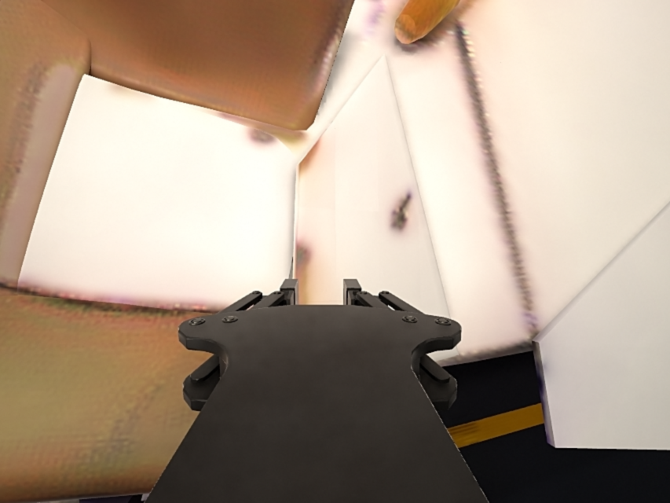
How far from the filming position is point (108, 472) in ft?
0.62

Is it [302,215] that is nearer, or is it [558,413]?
[302,215]

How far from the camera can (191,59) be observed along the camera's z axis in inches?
9.97

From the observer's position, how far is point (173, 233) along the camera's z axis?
235mm

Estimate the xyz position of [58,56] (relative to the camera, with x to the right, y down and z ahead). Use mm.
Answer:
(-257, -180, 222)

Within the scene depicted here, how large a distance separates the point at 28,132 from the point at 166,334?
212mm

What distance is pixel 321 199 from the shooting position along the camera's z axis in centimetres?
26.9

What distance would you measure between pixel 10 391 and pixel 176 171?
0.21 metres

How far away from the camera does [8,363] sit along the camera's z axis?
18.0 centimetres

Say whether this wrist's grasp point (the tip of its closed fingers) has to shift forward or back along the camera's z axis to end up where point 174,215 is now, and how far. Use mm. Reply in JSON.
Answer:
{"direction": "forward", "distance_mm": 84}

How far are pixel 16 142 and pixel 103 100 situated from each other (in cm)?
7.7

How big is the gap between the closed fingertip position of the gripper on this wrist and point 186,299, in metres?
0.15

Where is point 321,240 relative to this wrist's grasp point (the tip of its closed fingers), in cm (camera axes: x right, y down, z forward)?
(-0.6, -3.6, 11.1)

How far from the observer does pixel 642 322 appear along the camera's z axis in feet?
1.15

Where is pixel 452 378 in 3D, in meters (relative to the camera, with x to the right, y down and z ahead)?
(0.039, 0.042, 0.088)

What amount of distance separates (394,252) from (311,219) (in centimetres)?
9.8

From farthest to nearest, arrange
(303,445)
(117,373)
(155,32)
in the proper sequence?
(155,32) → (117,373) → (303,445)

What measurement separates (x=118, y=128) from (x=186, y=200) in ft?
0.30

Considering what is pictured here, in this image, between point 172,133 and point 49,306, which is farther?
point 172,133

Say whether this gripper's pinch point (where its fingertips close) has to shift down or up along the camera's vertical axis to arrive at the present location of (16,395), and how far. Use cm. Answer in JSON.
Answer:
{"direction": "down", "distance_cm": 8.1}

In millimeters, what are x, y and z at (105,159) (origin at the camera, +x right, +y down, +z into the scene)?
(-214, -86, 226)

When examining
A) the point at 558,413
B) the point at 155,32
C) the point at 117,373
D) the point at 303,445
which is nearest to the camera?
the point at 303,445

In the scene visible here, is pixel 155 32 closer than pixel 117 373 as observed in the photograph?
No

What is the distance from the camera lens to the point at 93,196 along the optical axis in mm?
219

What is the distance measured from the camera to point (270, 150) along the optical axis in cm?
27.1

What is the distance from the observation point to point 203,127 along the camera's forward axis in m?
0.26

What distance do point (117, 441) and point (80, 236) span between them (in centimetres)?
17.2
